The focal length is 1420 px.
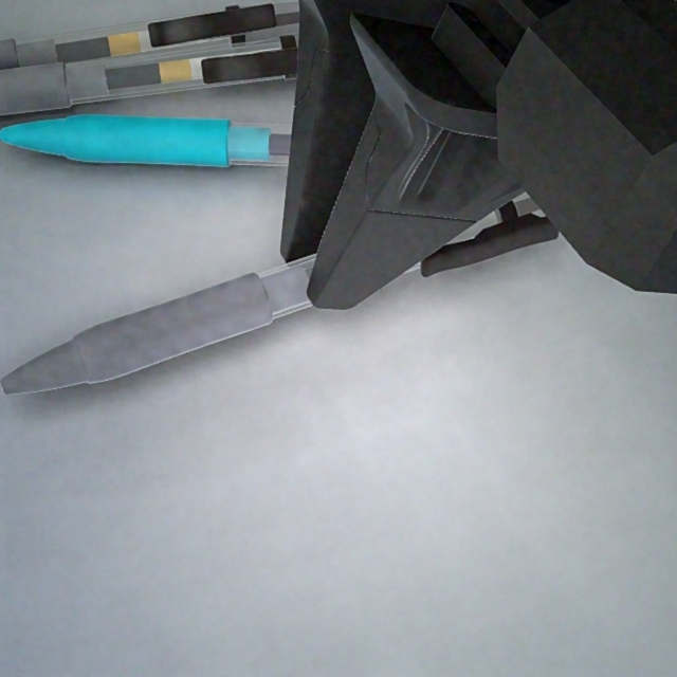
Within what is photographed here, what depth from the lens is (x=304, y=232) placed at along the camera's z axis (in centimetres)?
30.5

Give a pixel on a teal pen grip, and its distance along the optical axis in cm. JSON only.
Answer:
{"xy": [96, 129], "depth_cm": 34.8}

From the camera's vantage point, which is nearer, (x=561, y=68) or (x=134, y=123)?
(x=561, y=68)

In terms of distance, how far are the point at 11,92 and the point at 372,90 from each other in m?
0.115

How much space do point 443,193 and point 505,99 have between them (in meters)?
0.068

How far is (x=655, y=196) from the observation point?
190 millimetres

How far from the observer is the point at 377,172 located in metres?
0.270

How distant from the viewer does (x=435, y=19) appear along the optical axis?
290 mm

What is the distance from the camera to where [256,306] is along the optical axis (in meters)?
0.300

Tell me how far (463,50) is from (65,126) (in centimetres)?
13.6

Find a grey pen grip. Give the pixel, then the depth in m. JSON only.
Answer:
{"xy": [37, 84], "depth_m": 0.362}

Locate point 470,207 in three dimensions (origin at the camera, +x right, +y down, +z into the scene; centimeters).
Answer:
(2.6, -2.6, 28.5)

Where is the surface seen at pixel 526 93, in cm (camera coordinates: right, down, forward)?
(2.8, -3.6, 20.9)

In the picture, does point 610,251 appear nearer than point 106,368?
Yes

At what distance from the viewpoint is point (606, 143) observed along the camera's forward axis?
0.195 m

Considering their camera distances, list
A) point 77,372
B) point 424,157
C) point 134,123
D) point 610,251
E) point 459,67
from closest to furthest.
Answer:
point 610,251 < point 459,67 < point 424,157 < point 77,372 < point 134,123

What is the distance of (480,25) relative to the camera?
24.9 cm

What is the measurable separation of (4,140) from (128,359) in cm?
9.1

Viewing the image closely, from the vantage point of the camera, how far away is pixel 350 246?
285mm
